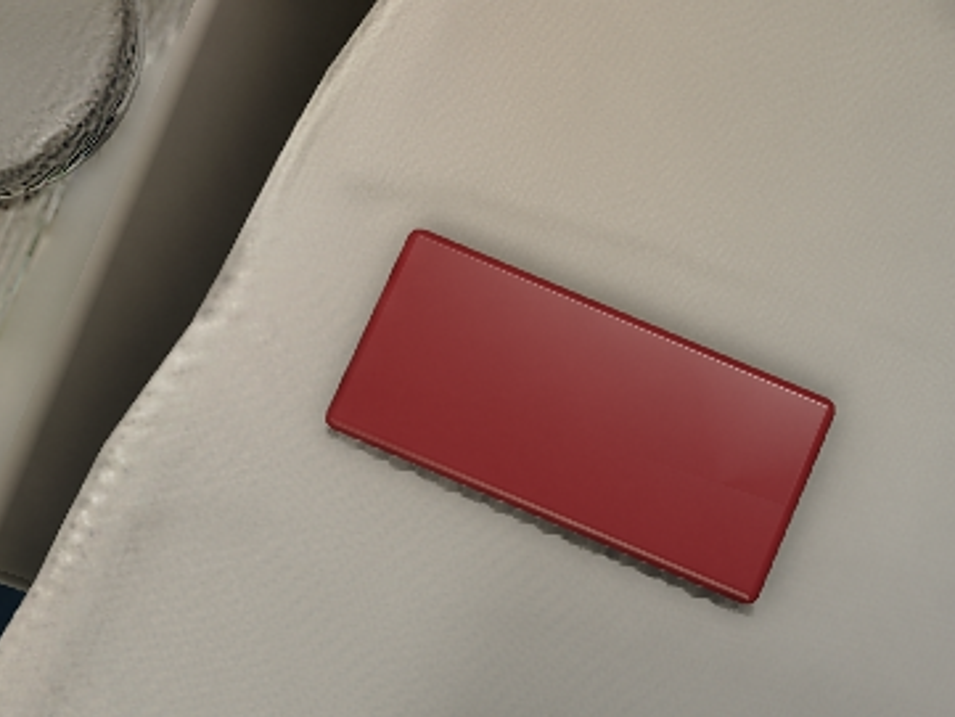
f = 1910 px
> Give the true size of the red rectangular block along its longest axis. A rough figure will do.
15cm.
> need width of the red rectangular block
A rough figure will do.
7cm.
